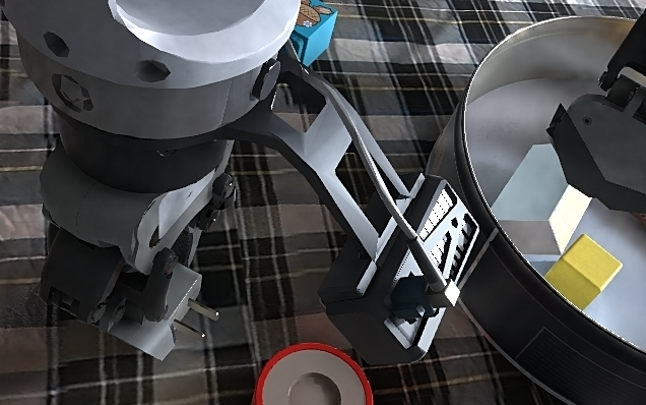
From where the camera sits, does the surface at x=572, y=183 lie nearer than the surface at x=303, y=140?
No.
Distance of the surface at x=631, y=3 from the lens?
About 61.5 centimetres from the camera.
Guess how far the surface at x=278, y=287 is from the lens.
It's roughly 38.2 centimetres from the lens.
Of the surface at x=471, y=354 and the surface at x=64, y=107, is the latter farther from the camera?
No.
